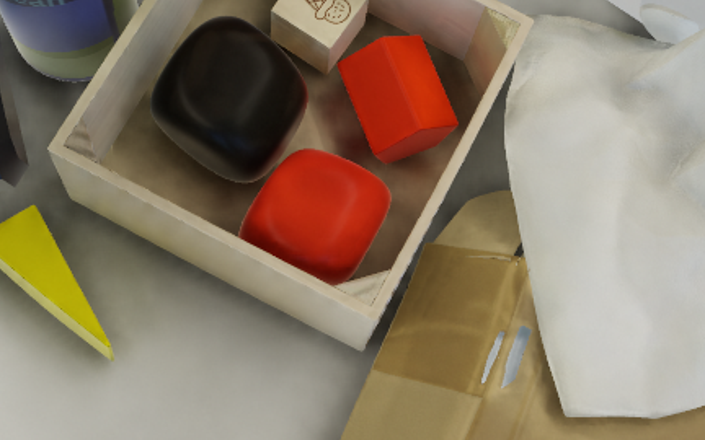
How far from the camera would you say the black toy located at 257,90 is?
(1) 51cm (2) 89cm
(1) 51cm
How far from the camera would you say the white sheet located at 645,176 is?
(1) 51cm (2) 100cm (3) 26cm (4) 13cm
(1) 51cm
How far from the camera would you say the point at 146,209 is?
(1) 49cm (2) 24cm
(1) 49cm
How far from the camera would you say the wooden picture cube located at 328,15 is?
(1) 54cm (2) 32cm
(1) 54cm
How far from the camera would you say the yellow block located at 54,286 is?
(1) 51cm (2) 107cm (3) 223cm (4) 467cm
(1) 51cm
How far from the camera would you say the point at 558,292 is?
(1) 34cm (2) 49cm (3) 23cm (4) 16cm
(2) 49cm
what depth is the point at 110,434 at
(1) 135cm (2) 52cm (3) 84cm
(2) 52cm
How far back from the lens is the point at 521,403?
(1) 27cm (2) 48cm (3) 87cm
(2) 48cm
